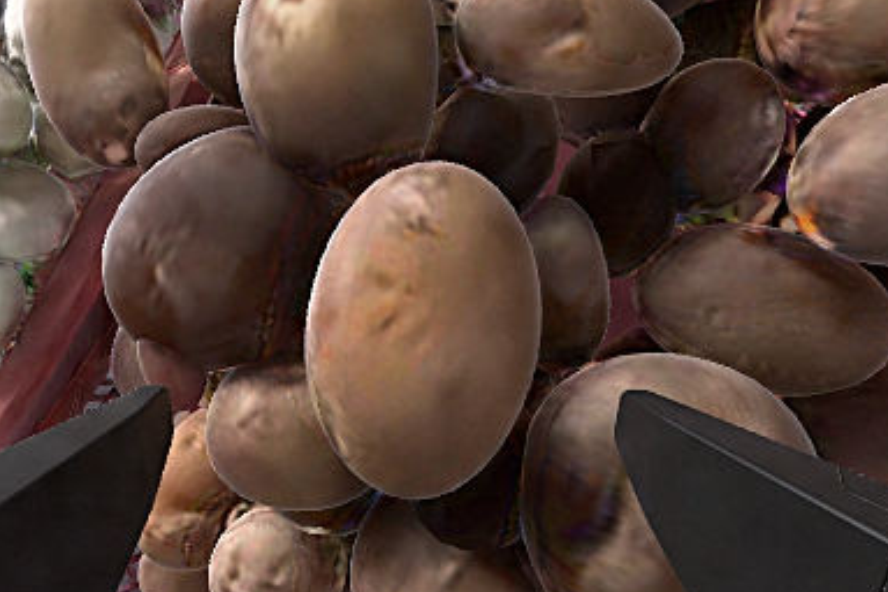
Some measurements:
Longest visible extent of the potato seen at (455, 391)?
Approximately 3.4 in.

From this photo, how wide is the potato seen at (455, 391)?
2.4 in wide.

Depth to the potato seen at (455, 391), please.
It's roughly 5.7 in from the lens.

